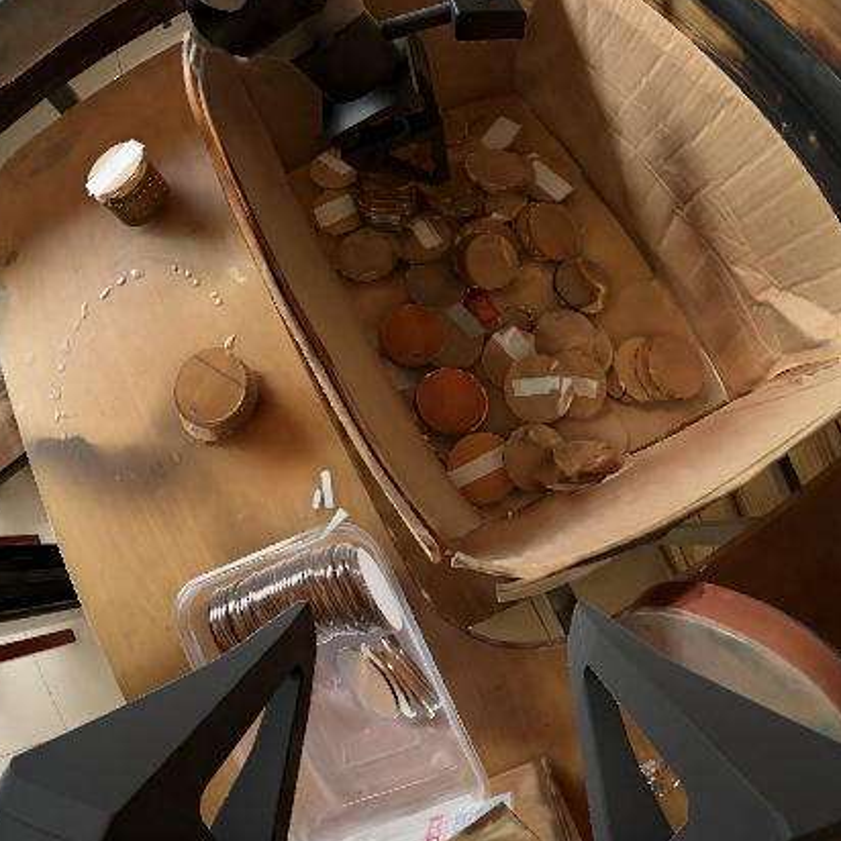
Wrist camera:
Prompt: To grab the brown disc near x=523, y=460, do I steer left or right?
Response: Right

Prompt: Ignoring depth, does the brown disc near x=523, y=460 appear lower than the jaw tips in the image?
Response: No

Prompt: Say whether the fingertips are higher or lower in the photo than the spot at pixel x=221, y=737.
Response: Higher

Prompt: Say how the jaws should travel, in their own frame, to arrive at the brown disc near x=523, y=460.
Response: Right by 59 mm, then down by 64 mm, then forward by 234 mm

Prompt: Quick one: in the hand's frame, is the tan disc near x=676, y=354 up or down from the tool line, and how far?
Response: Up by 8 mm

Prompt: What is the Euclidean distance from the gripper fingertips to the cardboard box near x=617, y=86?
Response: 371 mm

